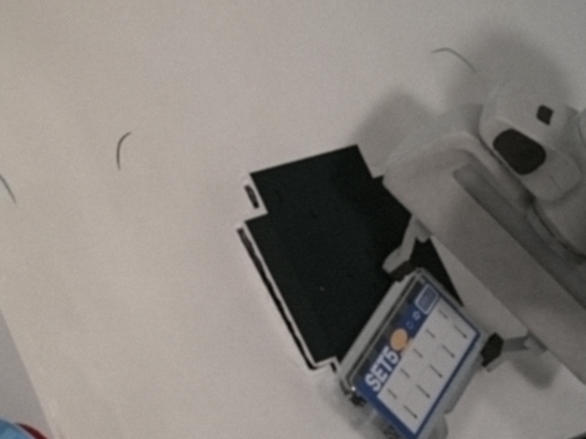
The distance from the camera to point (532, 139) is 5.3 ft.
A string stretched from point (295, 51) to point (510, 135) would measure 0.7 ft.
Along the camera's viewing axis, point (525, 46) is 6.3 ft out.
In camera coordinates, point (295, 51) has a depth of 5.8 ft.
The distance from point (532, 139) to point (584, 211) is 0.2 ft.
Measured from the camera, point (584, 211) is 5.3 ft away.
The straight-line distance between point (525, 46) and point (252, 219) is 1.1 ft.
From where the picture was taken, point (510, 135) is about 5.3 ft away.
